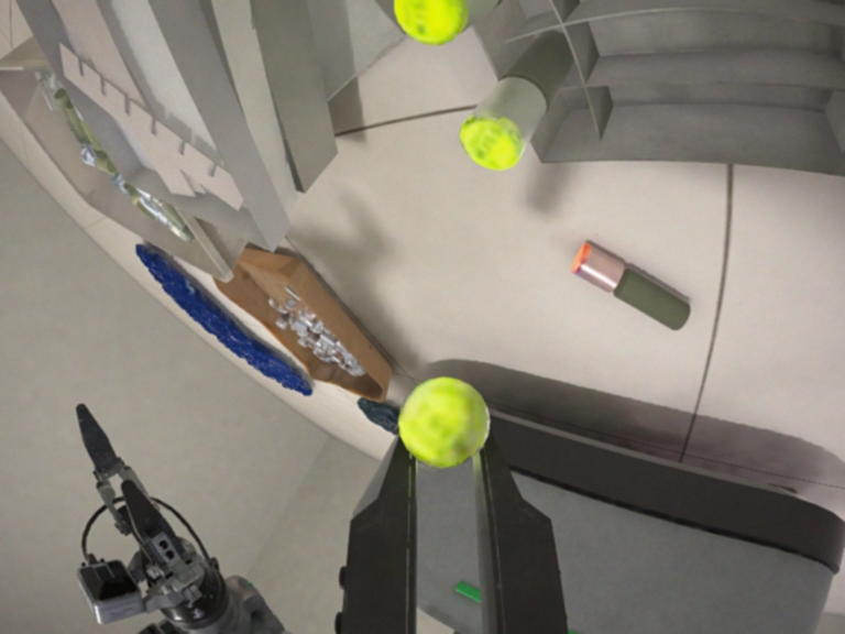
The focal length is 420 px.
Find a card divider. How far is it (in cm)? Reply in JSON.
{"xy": [161, 135], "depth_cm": 17.1}
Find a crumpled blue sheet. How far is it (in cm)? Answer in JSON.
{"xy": [225, 326], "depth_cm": 96.8}
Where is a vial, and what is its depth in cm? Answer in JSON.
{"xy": [450, 413], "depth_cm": 8.7}
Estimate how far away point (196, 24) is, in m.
0.104
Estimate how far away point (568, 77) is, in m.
0.134
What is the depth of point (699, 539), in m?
0.249
